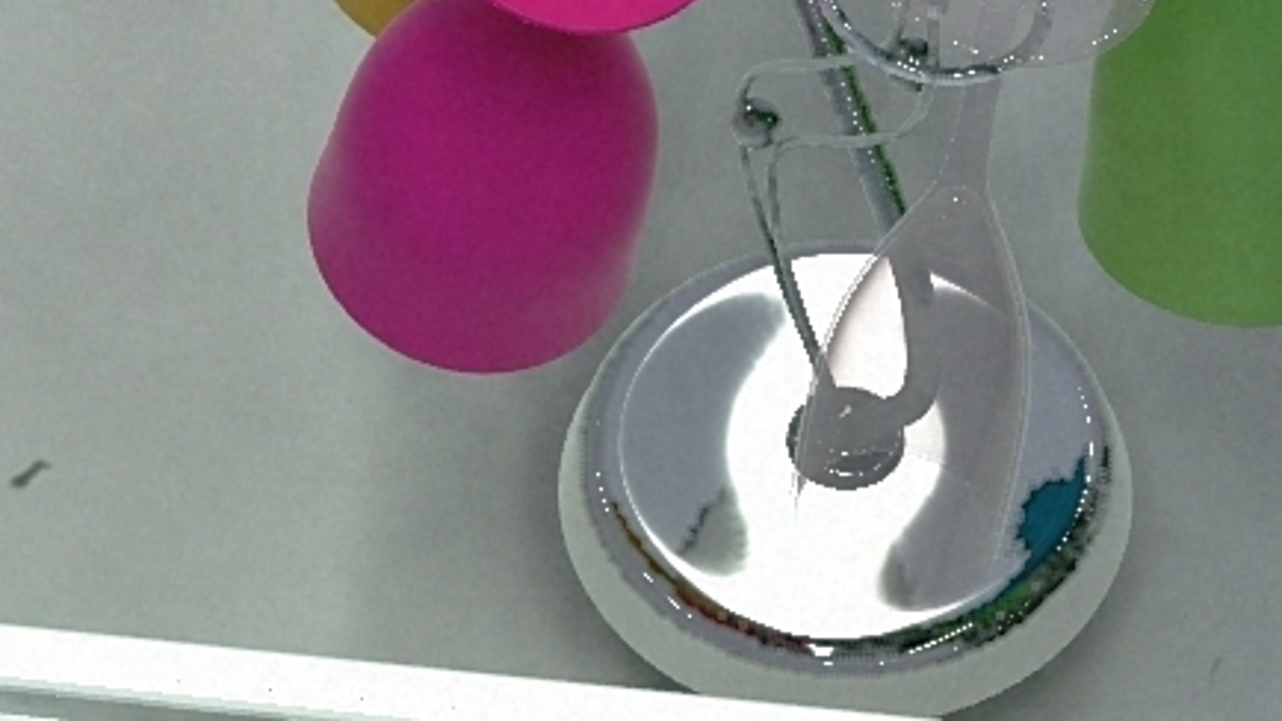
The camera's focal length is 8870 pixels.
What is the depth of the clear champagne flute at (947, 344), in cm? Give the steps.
True span ≈ 4.9 cm
Endpoints: (830, 321), (1030, 361)
Span in pixels = √((1030 − 830)² + (361 − 321)²) = 204 px
Depth = focal length × true span / span in pixels = 8870 × 4.9 / 204 = 213.1 cm
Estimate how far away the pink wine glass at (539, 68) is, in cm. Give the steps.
True span ≈ 6.8 cm
Endpoints: (392, 19), (658, 108)
Span in pixels = √((658 − 392)² + (108 − 19)²) = 280 px
Depth = focal length × true span / span in pixels = 8870 × 6.8 / 280 = 215.4 cm
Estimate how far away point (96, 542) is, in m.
2.43
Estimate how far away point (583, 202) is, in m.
2.15
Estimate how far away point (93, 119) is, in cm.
250.5
